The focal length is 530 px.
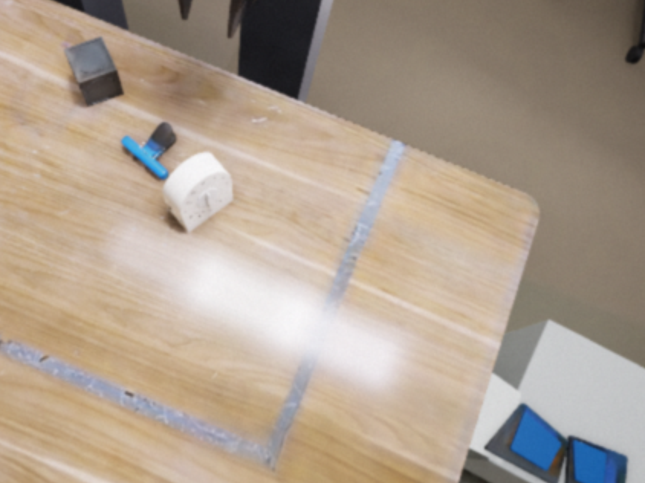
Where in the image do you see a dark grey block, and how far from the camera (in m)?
[92,80], 0.676 m

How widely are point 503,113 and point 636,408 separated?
1.02 m

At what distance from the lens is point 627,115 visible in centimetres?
201.2

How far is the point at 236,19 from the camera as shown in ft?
1.95

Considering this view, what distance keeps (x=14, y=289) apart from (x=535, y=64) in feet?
6.24

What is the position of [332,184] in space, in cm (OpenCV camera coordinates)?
(0.9, -7.6, 74.5)

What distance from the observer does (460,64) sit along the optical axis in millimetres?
1962

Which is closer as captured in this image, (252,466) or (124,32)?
(252,466)

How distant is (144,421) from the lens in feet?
1.96

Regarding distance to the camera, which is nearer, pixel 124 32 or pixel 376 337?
pixel 376 337

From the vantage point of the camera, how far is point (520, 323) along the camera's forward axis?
1683 millimetres

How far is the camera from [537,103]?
1.96m

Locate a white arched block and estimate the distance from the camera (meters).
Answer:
(213, 191), 0.653 meters

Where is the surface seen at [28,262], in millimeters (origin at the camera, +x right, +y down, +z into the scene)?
(-373, 26, 630)

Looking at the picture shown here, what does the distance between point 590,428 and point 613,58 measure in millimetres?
1383

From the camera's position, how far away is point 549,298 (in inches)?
68.03

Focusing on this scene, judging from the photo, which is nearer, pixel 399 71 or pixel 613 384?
pixel 613 384

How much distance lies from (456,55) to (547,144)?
432mm

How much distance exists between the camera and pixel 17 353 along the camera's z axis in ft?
1.94
